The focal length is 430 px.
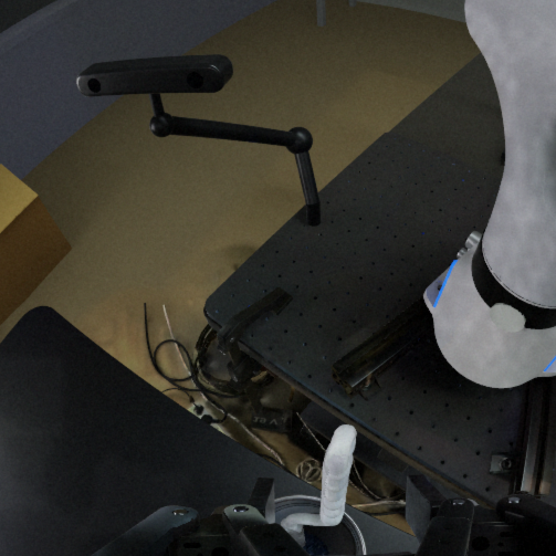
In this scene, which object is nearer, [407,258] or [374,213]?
[407,258]

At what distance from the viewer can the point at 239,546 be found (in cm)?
10.4

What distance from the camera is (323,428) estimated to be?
3.612 feet

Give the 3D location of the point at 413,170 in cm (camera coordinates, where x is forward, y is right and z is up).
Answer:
(68.8, 23.0, 18.4)

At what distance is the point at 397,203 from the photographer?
0.645 meters

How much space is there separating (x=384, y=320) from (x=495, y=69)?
349mm

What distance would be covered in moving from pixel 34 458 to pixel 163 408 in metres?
0.212

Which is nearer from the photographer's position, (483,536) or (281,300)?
(483,536)

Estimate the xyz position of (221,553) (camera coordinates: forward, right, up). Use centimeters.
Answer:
(11.5, -1.9, -8.7)

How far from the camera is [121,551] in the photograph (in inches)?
3.51

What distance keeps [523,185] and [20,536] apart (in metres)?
0.685

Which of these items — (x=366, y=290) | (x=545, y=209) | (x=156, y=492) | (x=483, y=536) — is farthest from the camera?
(x=366, y=290)

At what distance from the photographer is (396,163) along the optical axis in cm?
70.3

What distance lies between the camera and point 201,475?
0.473 meters

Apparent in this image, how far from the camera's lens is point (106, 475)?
48.0cm

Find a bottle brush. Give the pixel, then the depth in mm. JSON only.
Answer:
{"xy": [345, 443], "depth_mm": 161}

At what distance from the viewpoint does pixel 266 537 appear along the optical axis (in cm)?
9.6

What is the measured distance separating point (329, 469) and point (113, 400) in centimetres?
46.2
